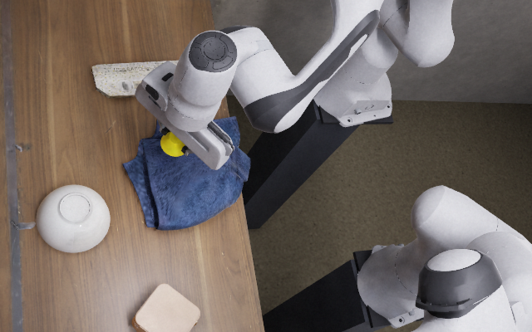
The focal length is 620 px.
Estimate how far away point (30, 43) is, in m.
1.35
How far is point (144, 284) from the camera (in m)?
1.22
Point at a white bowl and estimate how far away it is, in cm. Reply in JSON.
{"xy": [73, 210], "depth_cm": 116.7}
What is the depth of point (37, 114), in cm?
129.1
